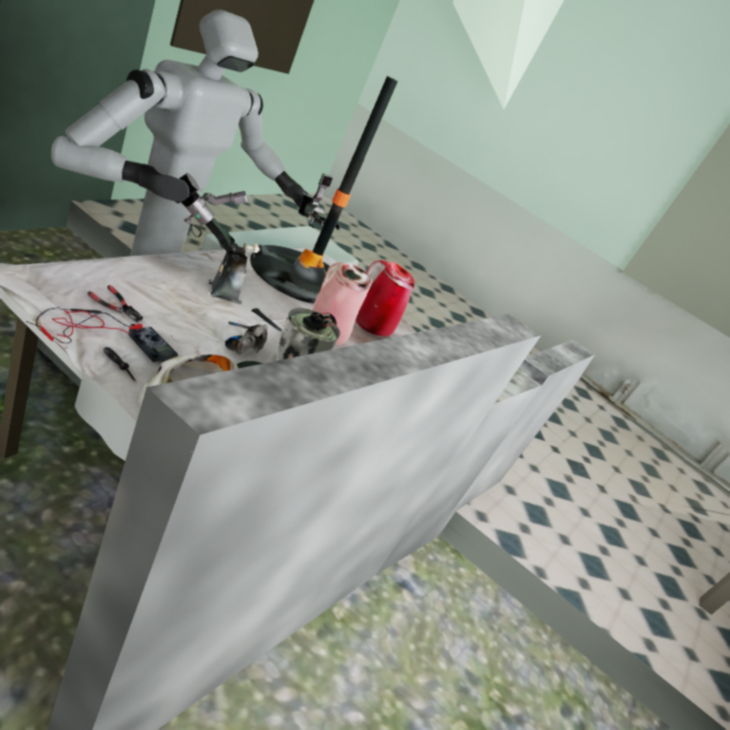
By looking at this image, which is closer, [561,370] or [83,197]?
[561,370]

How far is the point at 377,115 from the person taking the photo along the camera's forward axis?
208.4cm

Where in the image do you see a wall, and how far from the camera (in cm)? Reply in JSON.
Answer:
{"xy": [412, 417], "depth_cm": 138.6}

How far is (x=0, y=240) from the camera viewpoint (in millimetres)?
2946

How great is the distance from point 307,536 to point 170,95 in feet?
4.373

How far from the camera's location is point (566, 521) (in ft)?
9.167

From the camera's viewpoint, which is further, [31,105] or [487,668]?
[31,105]

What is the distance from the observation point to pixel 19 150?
2838mm

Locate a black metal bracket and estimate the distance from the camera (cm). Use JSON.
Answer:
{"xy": [226, 274], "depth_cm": 198.2}

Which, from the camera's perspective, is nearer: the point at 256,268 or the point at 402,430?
the point at 402,430

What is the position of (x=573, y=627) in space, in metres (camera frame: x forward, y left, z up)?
(2.372, -0.822, -1.035)

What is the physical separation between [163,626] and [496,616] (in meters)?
1.575

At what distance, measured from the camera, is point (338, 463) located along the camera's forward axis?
124.9 centimetres

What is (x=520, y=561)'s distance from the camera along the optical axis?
7.968 ft

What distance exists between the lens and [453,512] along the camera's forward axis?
2.495 meters

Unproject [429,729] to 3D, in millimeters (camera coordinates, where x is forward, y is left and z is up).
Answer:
(1858, -198, -1125)

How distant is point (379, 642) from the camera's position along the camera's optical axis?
6.672 feet

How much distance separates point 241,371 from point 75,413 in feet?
5.192

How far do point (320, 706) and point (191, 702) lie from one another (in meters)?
0.385
